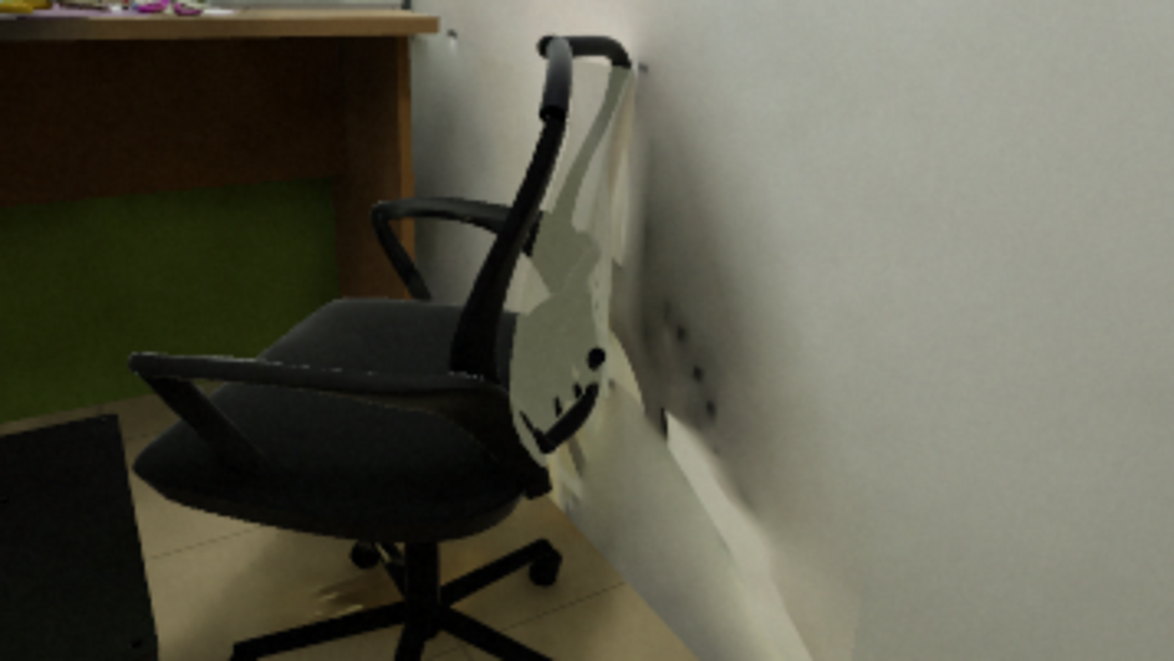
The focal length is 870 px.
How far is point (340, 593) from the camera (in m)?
1.480
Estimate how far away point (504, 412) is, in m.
0.944
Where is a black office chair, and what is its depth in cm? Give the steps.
Location: (363, 419)
Edge pixels: (168, 428), (561, 445)
Apparent span = sqrt((561 - 168)^2 + (445 - 428)^2) = 393 px
Real span: about 48.4 cm
Depth = focal length * real span / apparent span = 870 * 48.4 / 393 = 107.1 cm
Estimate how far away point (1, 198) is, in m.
1.719
